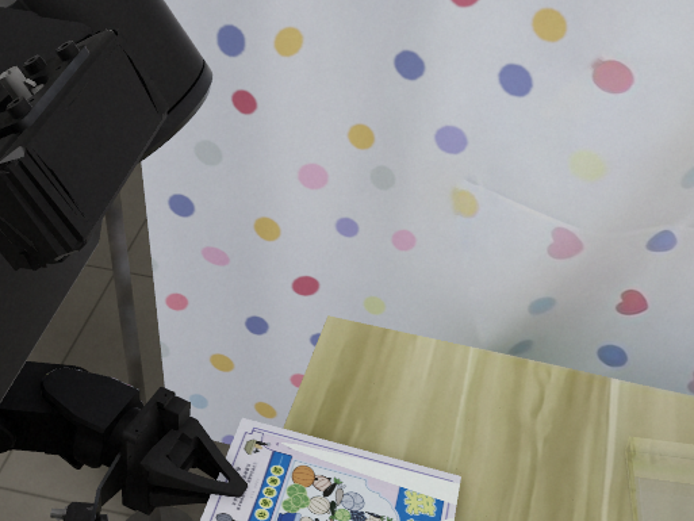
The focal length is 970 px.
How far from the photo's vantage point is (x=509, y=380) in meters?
0.980

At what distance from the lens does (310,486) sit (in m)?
0.839

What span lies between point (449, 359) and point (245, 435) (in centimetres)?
24.0

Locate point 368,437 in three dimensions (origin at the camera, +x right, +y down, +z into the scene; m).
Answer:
(0.020, 0.167, 0.915)

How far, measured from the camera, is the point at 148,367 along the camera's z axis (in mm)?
1958

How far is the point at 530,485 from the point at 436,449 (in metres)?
0.091

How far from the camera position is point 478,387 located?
97.1cm

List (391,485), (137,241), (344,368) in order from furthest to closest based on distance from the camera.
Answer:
(137,241)
(344,368)
(391,485)

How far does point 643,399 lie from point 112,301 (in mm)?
1383

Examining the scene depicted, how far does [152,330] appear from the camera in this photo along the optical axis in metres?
2.036

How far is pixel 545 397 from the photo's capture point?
96.6 centimetres

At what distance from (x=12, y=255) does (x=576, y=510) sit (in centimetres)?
68.0

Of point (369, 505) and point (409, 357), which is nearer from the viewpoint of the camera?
point (369, 505)

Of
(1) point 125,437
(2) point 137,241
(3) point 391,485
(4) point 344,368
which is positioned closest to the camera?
(1) point 125,437

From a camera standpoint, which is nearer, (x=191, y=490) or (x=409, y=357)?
(x=191, y=490)

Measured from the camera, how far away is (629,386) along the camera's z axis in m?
0.984

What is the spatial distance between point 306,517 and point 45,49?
0.505 metres

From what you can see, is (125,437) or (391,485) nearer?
(125,437)

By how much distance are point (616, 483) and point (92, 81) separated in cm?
70.8

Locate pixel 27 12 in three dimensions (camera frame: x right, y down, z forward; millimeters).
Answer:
(-149, -115, 451)

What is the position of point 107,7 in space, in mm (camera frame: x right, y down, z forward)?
(-122, -129, 495)

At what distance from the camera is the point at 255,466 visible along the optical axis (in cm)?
84.7

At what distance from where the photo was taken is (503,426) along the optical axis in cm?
93.4
